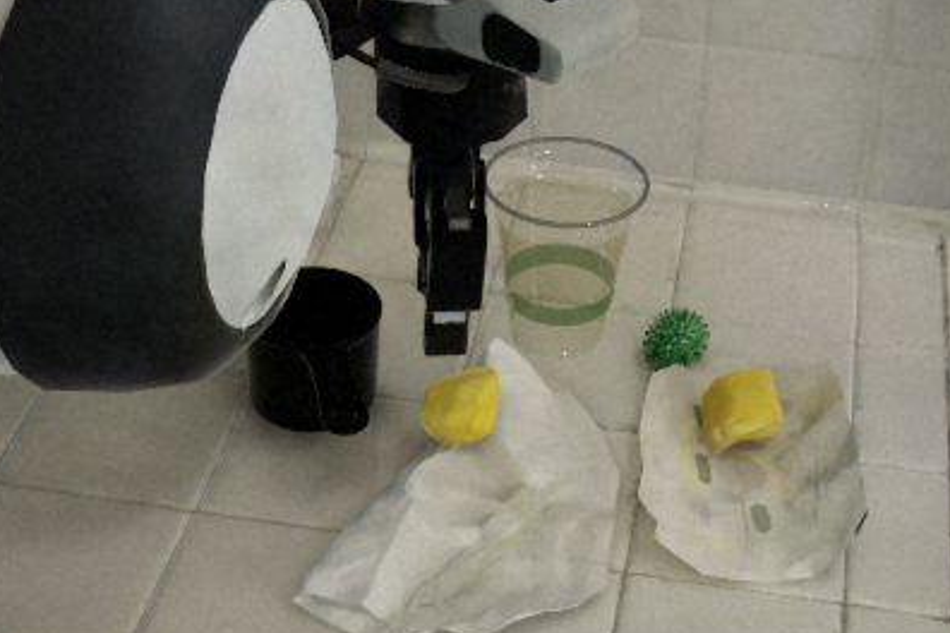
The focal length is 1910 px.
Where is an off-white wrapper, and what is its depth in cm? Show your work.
Position in the image: (740, 502)
Edge pixels: (643, 467), (860, 467)
Span in the image = 860 - 643 = 217 px
True span ≈ 11.3 cm
Distance = focal length * true span / span in the image = 1910 * 11.3 / 217 = 99.5 cm
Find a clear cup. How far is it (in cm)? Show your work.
Position in the image: (588, 205)
Edge pixels: (568, 136), (568, 361)
Span in the image = 361 - 136 = 225 px
True span ≈ 13.0 cm
Distance = focal length * true span / span in the image = 1910 * 13.0 / 225 = 110.4 cm
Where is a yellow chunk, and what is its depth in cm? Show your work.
Position in the image: (473, 396)
Edge pixels: (420, 415), (498, 400)
Span in the image = sqrt((498 - 420)^2 + (415 - 400)^2) = 79 px
True span ≈ 4.3 cm
Distance = focal length * true span / span in the image = 1910 * 4.3 / 79 = 104.0 cm
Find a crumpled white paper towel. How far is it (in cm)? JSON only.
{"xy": [538, 456], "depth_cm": 101.8}
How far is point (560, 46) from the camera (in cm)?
83.5
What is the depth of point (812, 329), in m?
1.154
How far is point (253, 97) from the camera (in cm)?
36.8
